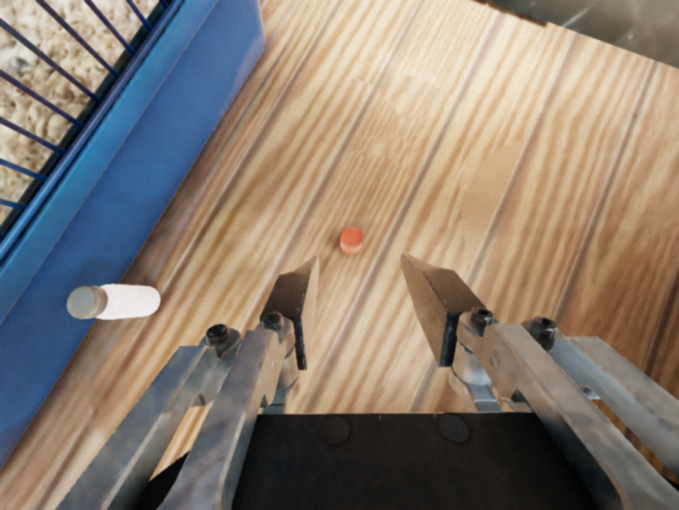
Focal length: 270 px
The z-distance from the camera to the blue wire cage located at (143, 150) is 17.5 centimeters.
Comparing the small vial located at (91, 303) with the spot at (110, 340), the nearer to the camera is the small vial located at (91, 303).
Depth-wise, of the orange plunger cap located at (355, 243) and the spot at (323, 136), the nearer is the orange plunger cap located at (355, 243).
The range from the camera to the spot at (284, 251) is 21.3 centimeters.
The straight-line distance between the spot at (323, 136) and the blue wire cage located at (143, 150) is 13.0 centimeters.
